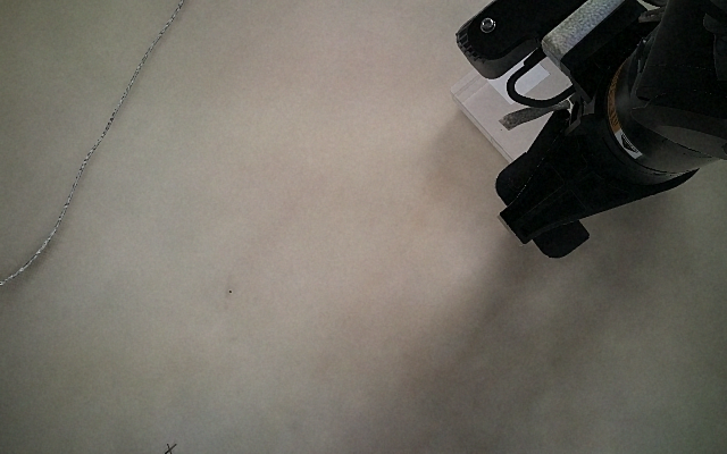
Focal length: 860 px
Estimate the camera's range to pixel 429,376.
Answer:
~20.6 in
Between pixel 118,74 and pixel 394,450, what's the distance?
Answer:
~13.6 in
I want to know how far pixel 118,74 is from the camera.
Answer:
~25.4 in
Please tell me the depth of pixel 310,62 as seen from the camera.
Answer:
~23.8 in
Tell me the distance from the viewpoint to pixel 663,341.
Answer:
~19.5 in
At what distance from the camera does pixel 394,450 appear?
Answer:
~20.4 in
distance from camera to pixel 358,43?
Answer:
~23.6 in
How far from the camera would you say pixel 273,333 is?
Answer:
~22.0 in
